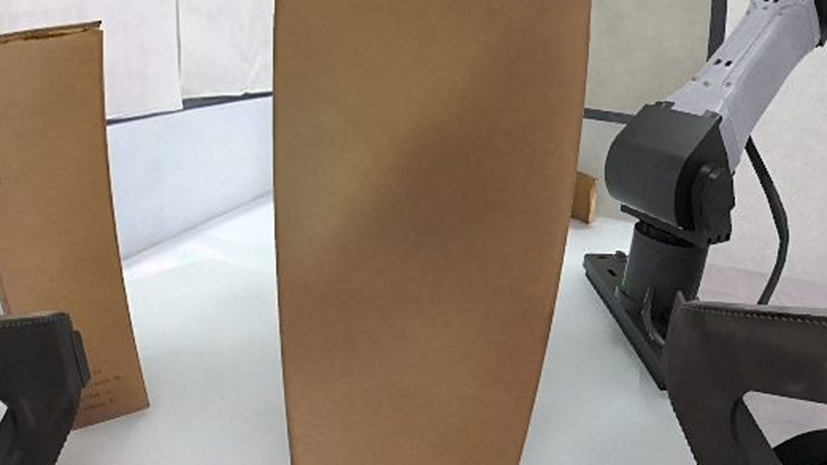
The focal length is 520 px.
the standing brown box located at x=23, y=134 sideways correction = Left: 16 centimetres.
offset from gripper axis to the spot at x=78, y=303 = It's 15 centimetres left and 6 centimetres down.
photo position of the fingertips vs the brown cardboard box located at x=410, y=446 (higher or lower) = Higher.
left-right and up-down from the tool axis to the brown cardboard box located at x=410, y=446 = Right: 1 centimetre, down: 5 centimetres.
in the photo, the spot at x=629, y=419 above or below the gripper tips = Below.
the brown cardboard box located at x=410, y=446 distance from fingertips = 6 centimetres.
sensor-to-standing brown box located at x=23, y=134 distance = 19 centimetres.
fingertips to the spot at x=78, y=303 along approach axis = 14 centimetres.
